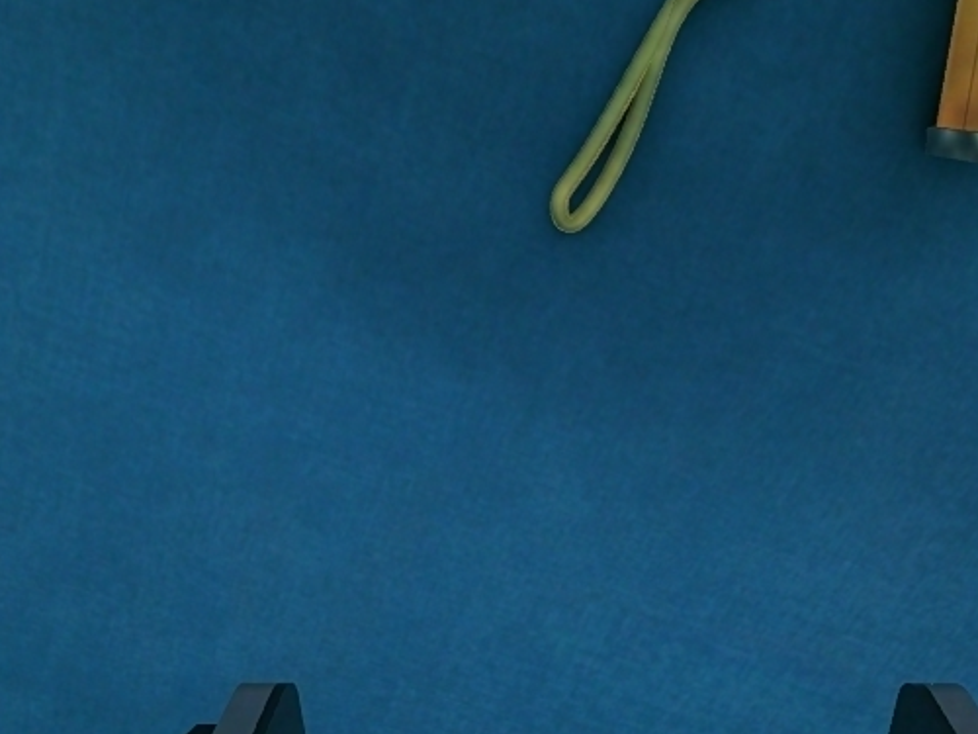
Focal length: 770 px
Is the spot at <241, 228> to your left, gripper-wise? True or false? true
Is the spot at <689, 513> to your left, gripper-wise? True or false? false
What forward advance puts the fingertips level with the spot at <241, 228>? 8.7 cm
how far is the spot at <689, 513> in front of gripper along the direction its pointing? 8.8 cm
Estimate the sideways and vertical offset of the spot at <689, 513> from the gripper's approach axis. right by 3.0 cm, then down by 2.1 cm
